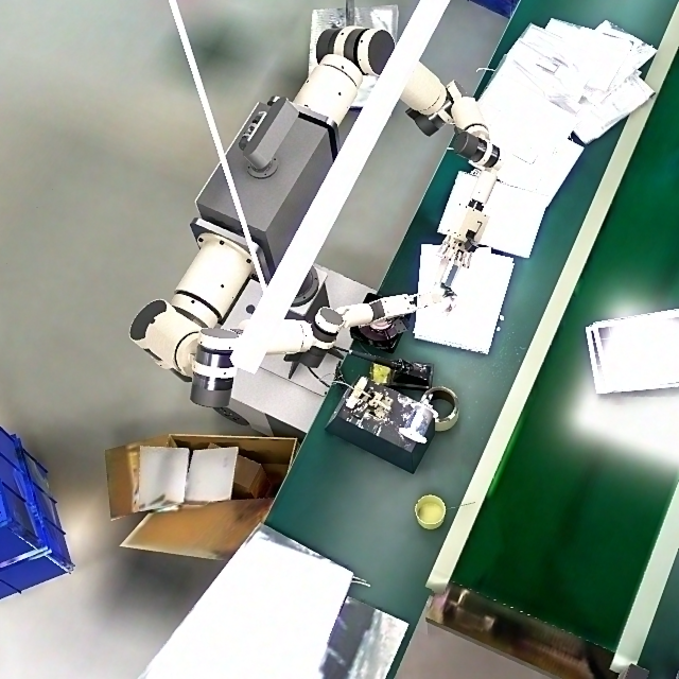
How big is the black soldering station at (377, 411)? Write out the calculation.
Actual size: about 24.0 cm
Edges: (343, 394), (432, 439)
Apparent size = sqrt((432 - 343)^2 + (439 - 394)^2) = 100 px
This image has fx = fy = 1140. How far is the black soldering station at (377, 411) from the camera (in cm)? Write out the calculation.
Depth = focal length * actual size / apparent size = 1140 * 24.0 / 100 = 273.6 cm
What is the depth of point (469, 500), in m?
2.699
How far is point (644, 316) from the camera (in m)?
2.835
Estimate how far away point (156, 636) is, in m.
3.380
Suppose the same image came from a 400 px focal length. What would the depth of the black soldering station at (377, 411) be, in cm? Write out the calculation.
Depth = focal length * actual size / apparent size = 400 * 24.0 / 100 = 96.0 cm
